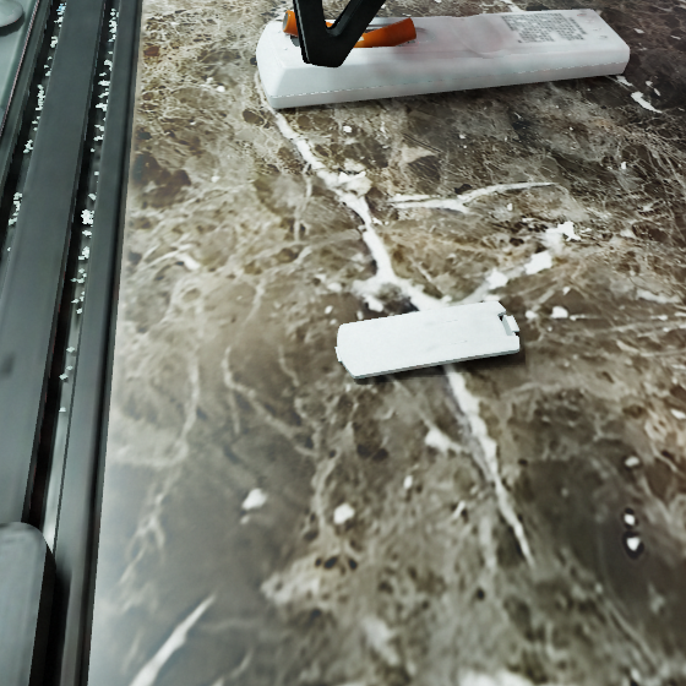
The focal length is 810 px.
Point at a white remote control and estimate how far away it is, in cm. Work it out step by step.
Location: (469, 58)
Edges: (258, 67), (613, 31)
Apparent size = √((613 − 258)² + (67 − 31)²) = 357 px
Actual size ≈ 18.0 cm
Distance from the camera = focal length × actual size ÷ apparent size = 810 × 18.0 ÷ 357 = 40.8 cm
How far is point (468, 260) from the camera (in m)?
0.31
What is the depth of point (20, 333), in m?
0.28
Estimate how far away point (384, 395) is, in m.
0.26
